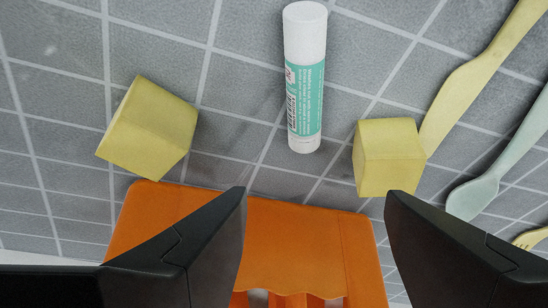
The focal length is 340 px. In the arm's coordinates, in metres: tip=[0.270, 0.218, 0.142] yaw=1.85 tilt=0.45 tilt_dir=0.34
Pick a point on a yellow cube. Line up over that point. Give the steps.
Yellow cube: pixel (377, 167)
Where the gripper would land: (304, 71)
Gap right in the image ≈ 0.043 m
Gap up in the image ≈ -0.053 m
Image right, in the arm's axes = (cos(yaw), sin(yaw)) = (cos(1.85), sin(1.85)) = (-0.276, 0.961)
Image up, in the arm's axes = (-sin(yaw), cos(yaw)) = (-0.961, -0.276)
Move = gap right × image right + gap up × image up = 0.043 × (-0.276, 0.961) + (-0.053) × (-0.961, -0.276) = (0.039, 0.056) m
Target = tip + move = (0.270, 0.218) + (0.039, 0.056) = (0.309, 0.274) m
Length of the move = √(0.039² + 0.056²) = 0.068 m
Lined up before moving (within 0.02 m)? 0.068 ≥ 0.02, so no
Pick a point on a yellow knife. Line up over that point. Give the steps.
Yellow knife: pixel (435, 127)
Where the gripper would land: (304, 71)
Gap right in the image ≈ 0.085 m
Gap up in the image ≈ -0.049 m
Image right, in the arm's axes = (cos(yaw), sin(yaw)) = (cos(1.85), sin(1.85)) = (-0.276, 0.961)
Image up, in the arm's axes = (-sin(yaw), cos(yaw)) = (-0.961, -0.276)
Move = gap right × image right + gap up × image up = 0.085 × (-0.276, 0.961) + (-0.049) × (-0.961, -0.276) = (0.024, 0.095) m
Target = tip + move = (0.270, 0.218) + (0.024, 0.095) = (0.294, 0.313) m
Length of the move = √(0.024² + 0.095²) = 0.098 m
Lined up before moving (within 0.02 m)? 0.098 ≥ 0.02, so no
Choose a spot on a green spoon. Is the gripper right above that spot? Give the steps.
Green spoon: pixel (547, 108)
Where the gripper would land: (304, 71)
Gap right in the image ≈ 0.140 m
Gap up in the image ≈ -0.030 m
Image right, in the arm's axes = (cos(yaw), sin(yaw)) = (cos(1.85), sin(1.85)) = (-0.276, 0.961)
Image up, in the arm's axes = (-sin(yaw), cos(yaw)) = (-0.961, -0.276)
Move = gap right × image right + gap up × image up = 0.140 × (-0.276, 0.961) + (-0.030) × (-0.961, -0.276) = (-0.010, 0.143) m
Target = tip + move = (0.270, 0.218) + (-0.010, 0.143) = (0.260, 0.361) m
Length of the move = √((-0.010)² + 0.143²) = 0.143 m
Lined up (within 0.02 m)? 0.143 ≥ 0.02, so no
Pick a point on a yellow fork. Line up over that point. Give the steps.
Yellow fork: pixel (530, 239)
Where the gripper would land: (304, 71)
Gap right in the image ≈ 0.227 m
Gap up in the image ≈ -0.193 m
Image right, in the arm's axes = (cos(yaw), sin(yaw)) = (cos(1.85), sin(1.85)) = (-0.276, 0.961)
Image up, in the arm's axes = (-sin(yaw), cos(yaw)) = (-0.961, -0.276)
Move = gap right × image right + gap up × image up = 0.227 × (-0.276, 0.961) + (-0.193) × (-0.961, -0.276) = (0.123, 0.271) m
Target = tip + move = (0.270, 0.218) + (0.123, 0.271) = (0.393, 0.489) m
Length of the move = √(0.123² + 0.271²) = 0.298 m
Lined up before moving (within 0.02 m)? 0.298 ≥ 0.02, so no
